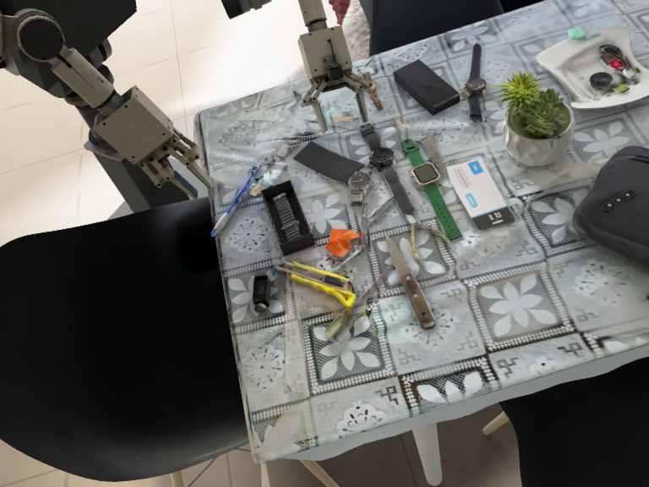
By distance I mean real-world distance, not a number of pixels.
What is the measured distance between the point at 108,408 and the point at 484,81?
1.045 m

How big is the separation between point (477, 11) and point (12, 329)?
1.308m

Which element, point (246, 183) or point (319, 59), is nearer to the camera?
point (319, 59)

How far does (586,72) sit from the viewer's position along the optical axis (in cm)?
125.8

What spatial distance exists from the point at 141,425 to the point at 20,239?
18.31 inches

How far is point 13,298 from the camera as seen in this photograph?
1.245 metres

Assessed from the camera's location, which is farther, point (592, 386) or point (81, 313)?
point (81, 313)

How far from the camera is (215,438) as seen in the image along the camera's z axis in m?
1.238

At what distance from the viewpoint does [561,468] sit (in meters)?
1.134

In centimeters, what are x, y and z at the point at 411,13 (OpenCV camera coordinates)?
(22.2, -58.2, 159.1)

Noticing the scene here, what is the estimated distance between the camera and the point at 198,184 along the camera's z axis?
2.025 m

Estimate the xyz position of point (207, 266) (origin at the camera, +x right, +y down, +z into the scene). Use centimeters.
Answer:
(-27.7, 5.5, 148.5)

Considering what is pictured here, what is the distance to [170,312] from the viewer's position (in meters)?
1.500

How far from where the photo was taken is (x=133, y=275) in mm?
1465

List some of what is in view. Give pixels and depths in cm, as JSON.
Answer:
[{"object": "wooden handled knife", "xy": [428, 324], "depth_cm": 97.2}, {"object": "white tray", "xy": [578, 61], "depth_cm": 127.1}, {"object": "smartwatch", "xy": [422, 171], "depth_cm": 117.1}, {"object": "white pot", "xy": [529, 136], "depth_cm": 108.4}, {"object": "dark grey strip", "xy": [325, 156], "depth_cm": 126.1}, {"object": "black box", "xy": [438, 92], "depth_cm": 128.2}]

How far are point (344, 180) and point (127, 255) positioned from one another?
57.1 centimetres

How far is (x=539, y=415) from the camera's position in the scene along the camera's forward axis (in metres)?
1.193

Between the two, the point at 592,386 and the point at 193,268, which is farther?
the point at 193,268
